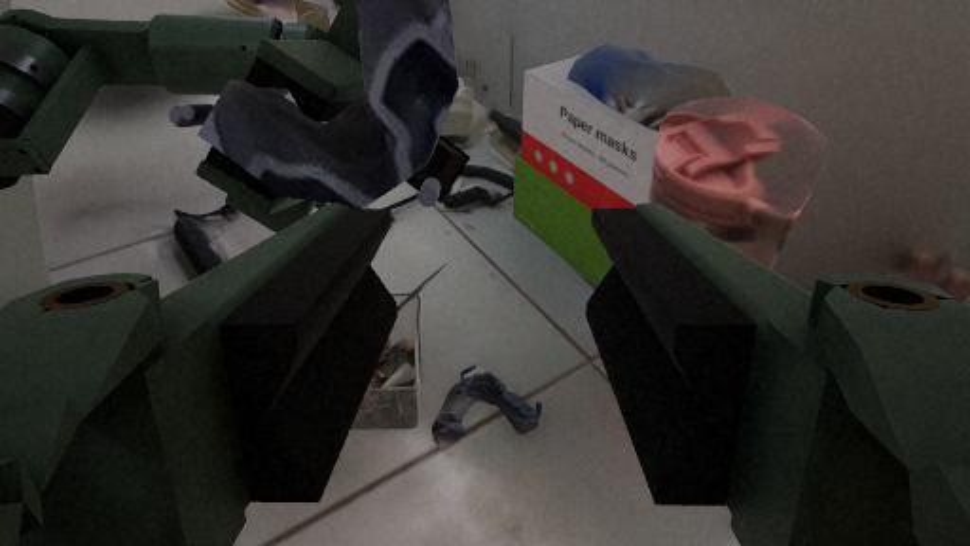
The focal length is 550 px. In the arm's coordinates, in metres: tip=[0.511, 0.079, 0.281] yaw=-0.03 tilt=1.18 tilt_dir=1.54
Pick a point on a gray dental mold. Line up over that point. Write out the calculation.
Gray dental mold: pixel (521, 416)
Going straight down, the gripper lands: below the image
Gap right in the image ≈ 0.022 m
Gap up in the image ≈ 0.164 m
Image right, in the arm's axes = (cos(yaw), sin(yaw)) = (cos(-0.03), sin(-0.03)) = (1.000, -0.030)
Image up, in the arm's axes = (-sin(yaw), cos(yaw)) = (0.030, 1.000)
Move = gap right * image right + gap up * image up = 0.022 * (1.000, -0.030) + 0.164 * (0.030, 1.000) = (0.027, 0.163) m
Goal = tip + move = (0.511, 0.079) + (0.027, 0.163) = (0.538, 0.242) m
Length of the move = sqrt(0.027^2 + 0.163^2) = 0.165 m
Lined up before the move (within 0.02 m)? 0.165 >= 0.02, so no
